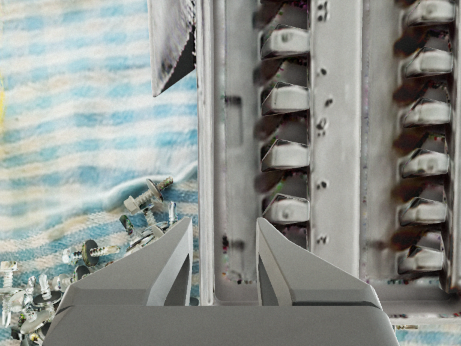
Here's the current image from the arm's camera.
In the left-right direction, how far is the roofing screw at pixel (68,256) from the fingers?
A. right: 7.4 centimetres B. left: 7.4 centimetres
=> B
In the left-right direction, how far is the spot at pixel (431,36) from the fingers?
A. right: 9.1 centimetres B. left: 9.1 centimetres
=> A
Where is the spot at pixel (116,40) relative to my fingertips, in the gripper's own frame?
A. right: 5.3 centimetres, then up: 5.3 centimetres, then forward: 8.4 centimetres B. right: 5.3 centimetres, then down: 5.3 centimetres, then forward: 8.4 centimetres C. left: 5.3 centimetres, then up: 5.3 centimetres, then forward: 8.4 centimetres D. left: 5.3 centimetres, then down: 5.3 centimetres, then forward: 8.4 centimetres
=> C
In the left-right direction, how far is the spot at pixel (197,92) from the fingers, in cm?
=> Left: 1.1 centimetres
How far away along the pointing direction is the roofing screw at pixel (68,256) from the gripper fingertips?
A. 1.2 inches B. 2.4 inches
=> A
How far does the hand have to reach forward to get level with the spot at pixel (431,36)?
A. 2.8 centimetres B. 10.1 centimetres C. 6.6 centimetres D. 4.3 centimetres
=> C
